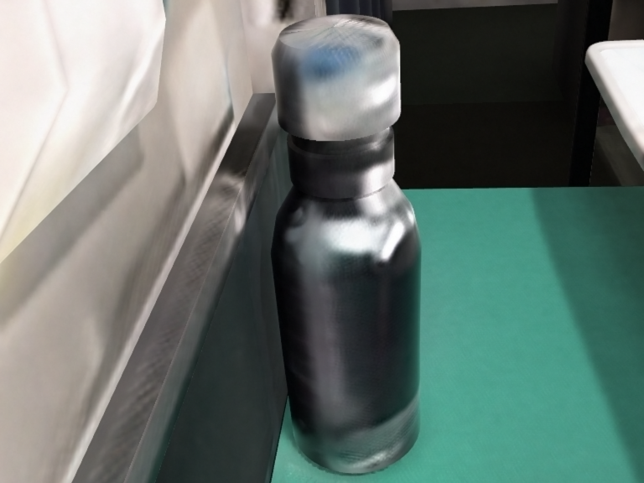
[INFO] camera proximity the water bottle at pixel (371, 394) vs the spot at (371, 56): the spot at (371, 56)
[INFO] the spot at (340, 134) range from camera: 31.4 cm
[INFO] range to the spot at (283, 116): 32.4 cm
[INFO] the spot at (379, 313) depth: 35.6 cm
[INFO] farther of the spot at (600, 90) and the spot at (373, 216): the spot at (600, 90)
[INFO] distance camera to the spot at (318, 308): 35.5 cm
